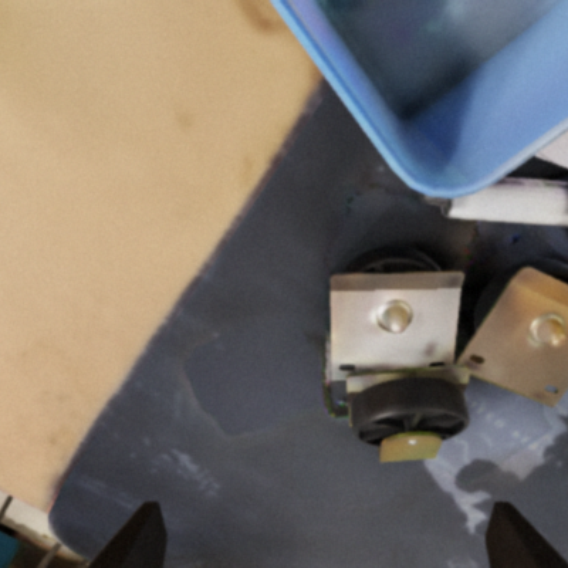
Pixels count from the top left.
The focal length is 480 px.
Question: gripper to pixel (467, 53): go left or go right?
Answer: Right.

Question: Should the end effector go left or right so it's aligned with pixel (558, 314)?
Answer: Right.

Question: How far should the end effector advance along its axis to be level with pixel (467, 53)?
Answer: 7.3 centimeters.

Question: How far must the jaws travel forward to reach the level of pixel (558, 314)?
Answer: 9.3 centimeters.

Question: Using the camera on my hand, how far up or down is pixel (467, 53) from where I point?
Answer: 8.8 centimeters up.

